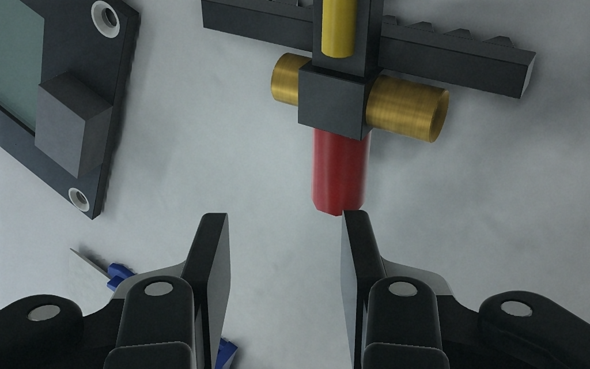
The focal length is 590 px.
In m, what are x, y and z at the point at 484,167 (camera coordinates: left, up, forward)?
(-0.058, 0.005, 0.178)

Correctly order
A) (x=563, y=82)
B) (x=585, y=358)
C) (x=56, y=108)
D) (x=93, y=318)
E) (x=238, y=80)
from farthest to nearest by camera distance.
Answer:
(x=56, y=108)
(x=238, y=80)
(x=563, y=82)
(x=93, y=318)
(x=585, y=358)

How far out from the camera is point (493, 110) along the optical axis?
0.17 m

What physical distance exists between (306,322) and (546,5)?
167 mm

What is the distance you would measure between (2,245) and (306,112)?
0.30 meters

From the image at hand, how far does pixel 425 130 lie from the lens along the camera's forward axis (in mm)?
150

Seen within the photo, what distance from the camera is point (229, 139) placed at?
22.7cm

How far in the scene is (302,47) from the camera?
169 millimetres

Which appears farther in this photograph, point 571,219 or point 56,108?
point 56,108

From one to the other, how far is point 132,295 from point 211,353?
25 millimetres

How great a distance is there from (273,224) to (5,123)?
0.15 metres

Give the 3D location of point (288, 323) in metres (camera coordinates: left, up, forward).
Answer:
(0.003, -0.064, 0.269)

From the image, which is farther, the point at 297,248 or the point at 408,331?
the point at 297,248

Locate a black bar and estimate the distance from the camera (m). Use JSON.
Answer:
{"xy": [339, 83], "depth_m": 0.154}

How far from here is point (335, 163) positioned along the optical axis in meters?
0.17

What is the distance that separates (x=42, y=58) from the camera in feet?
0.82

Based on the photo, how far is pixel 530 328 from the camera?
9.3cm

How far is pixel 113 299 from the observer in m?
0.11
